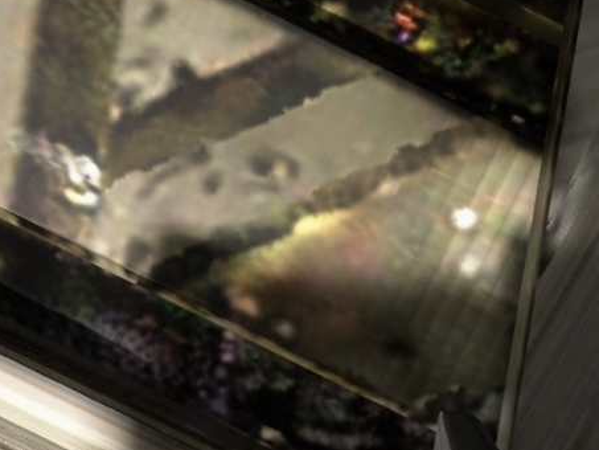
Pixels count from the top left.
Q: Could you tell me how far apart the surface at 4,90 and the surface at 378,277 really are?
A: ~0.061 m.
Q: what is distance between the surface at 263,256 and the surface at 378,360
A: ~0.023 m.
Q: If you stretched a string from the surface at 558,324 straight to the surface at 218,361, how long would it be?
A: ~0.054 m.
